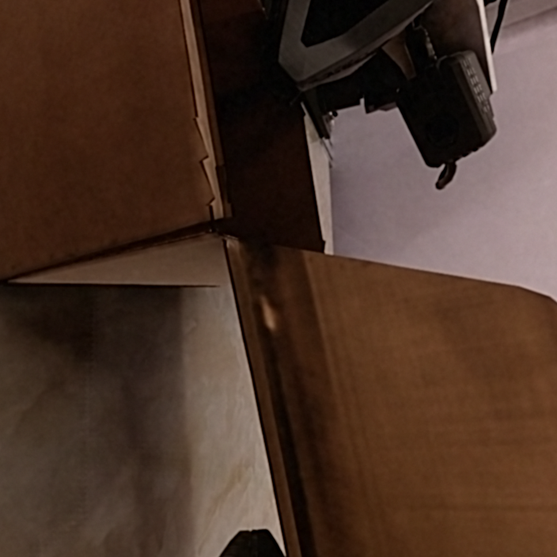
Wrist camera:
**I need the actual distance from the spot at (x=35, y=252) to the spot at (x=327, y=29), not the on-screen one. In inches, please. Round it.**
7

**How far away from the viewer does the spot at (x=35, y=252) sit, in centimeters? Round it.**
7

